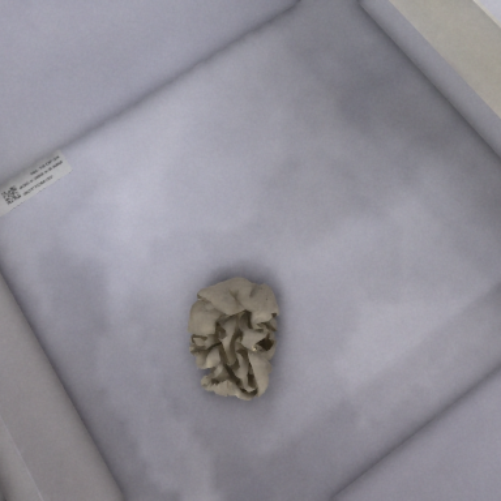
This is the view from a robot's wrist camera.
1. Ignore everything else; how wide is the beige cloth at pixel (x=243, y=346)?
approx. 6.8 cm
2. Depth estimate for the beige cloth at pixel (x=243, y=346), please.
approx. 23.3 cm
